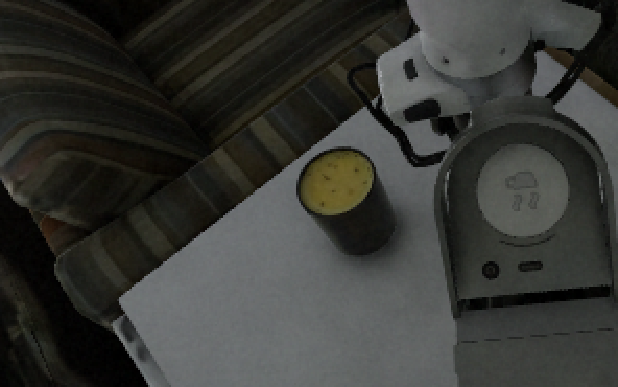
> At what distance from the camera does the dark candle jar @ [337, 206] appear? Answer in centimeters. No need to be exact. Reply in plain English.
The camera is 83 centimetres from the dark candle jar @ [337, 206].
> Need to know the nearer one: the point at [558, 377] or the point at [17, 237]. Reply in plain English.
I'd say the point at [558, 377].
> Need to know the nearer one: the point at [598, 116] or the point at [266, 49]. Reply in plain English.
The nearer one is the point at [598, 116].
> Need depth of the point at [443, 235] from the camera. Answer in centimeters. No need to be exact. Reply in plain English.
49 centimetres, roughly.
